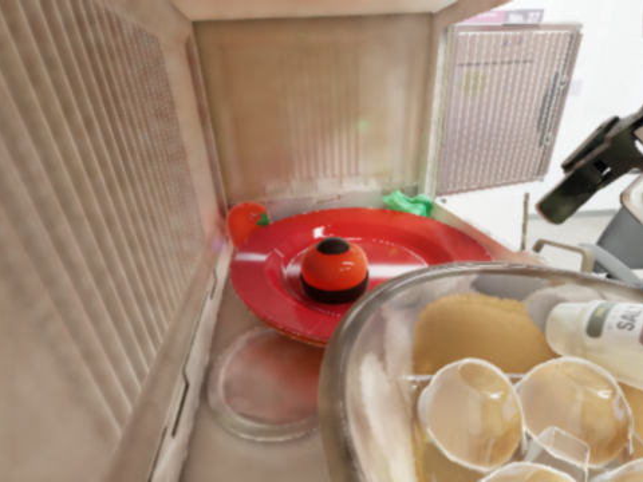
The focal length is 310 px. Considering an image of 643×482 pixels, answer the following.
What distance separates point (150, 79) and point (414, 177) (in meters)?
0.346

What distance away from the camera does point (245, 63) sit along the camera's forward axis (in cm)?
36.0

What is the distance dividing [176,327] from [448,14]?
0.404 meters

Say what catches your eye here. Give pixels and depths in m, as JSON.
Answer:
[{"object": "orange toy", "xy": [339, 263], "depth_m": 0.262}, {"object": "toy tomato", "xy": [248, 214], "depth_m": 0.371}]

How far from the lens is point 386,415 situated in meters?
0.163

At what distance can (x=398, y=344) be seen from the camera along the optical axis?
0.185 meters

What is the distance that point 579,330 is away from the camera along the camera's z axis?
155mm

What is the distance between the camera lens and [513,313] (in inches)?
7.81

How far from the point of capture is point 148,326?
16.8cm

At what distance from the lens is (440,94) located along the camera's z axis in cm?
37.6

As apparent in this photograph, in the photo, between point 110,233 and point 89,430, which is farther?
point 110,233

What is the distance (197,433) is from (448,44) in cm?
43.4

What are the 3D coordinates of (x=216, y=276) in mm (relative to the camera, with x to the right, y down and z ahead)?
(-104, 35, 305)

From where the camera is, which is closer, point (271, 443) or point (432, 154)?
point (271, 443)

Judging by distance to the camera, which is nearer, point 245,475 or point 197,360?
point 245,475

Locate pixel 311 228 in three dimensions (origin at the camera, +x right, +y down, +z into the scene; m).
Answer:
(-0.012, -0.016, 0.395)

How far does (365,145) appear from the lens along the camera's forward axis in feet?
1.384

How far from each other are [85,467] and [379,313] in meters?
0.140
